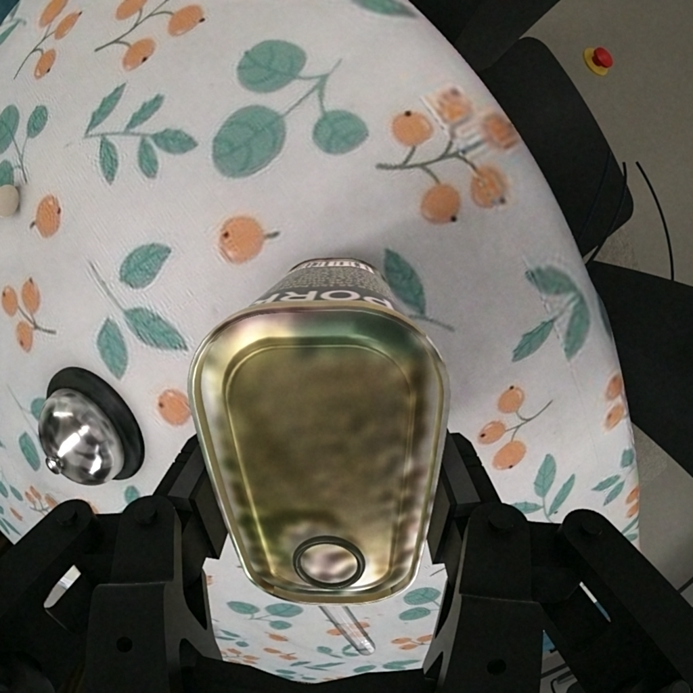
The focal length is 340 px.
State how much farther from the camera the glass tube seen at (x=339, y=619) is than the meat can seen at (x=281, y=415).
[A] 0.15 meters [B] 0.31 meters
[A]
I'd like the distance from the camera to the point at (x=367, y=619).
[A] 0.47 meters [B] 0.25 meters
[B]
How far into the scene is the point at (x=248, y=32), counting from the camera?
[A] 0.06 meters [B] 0.10 meters [C] 0.02 meters [D] 0.04 meters
[B]
how far away is the point at (x=570, y=338) from the camera in this shot
[A] 0.06 meters [B] 0.25 meters [C] 0.15 meters [D] 0.09 meters
[C]
Distance of the point at (x=547, y=442) from the lens?
[A] 0.36 meters [B] 0.18 meters
[B]
What depth does the camera see the point at (x=450, y=248) at?
[A] 0.14 meters [B] 0.06 meters [C] 0.04 meters [D] 0.09 meters
[A]
What depth does the camera see the point at (x=536, y=220) at?
[A] 0.07 meters [B] 0.13 meters [C] 0.26 meters
[B]
